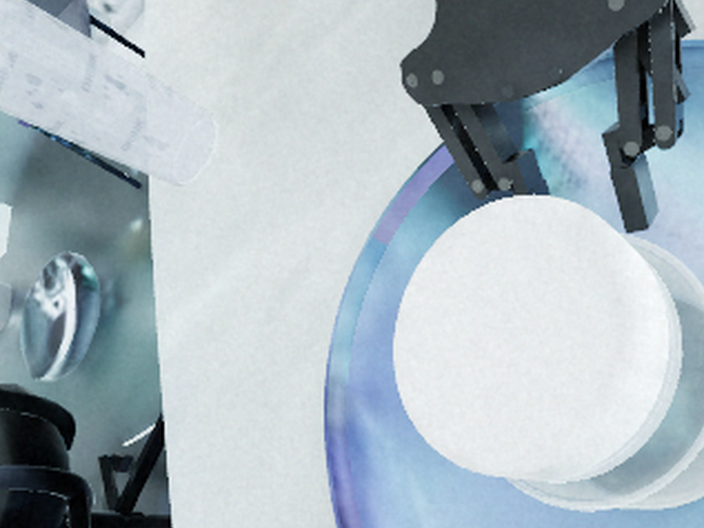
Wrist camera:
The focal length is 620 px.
<question>Let me know the depth of the water bottle at column 25, row 54. In cm, please. Tell me briefly.</question>
<answer>The camera is 40.5cm from the water bottle at column 25, row 54.</answer>
<question>How far does the camera sit from the spot at column 49, row 478 (cm)? Tell me briefly.</question>
<answer>Its depth is about 117.9cm.</answer>
<question>What distance is the spot at column 371, row 451 from the camera at (cm)? Tell me briefly.</question>
<answer>28.0cm from the camera.</answer>
<question>I'm trying to tell which is farther from the camera, the spot at column 454, row 471 or the spot at column 618, row 400. Tell me briefly.</question>
<answer>The spot at column 454, row 471 is the more distant one.</answer>
<question>Could you estimate how far the spot at column 45, row 478 is from the camera (cm)? Tell me briefly.</question>
<answer>Maybe 117.3cm.</answer>
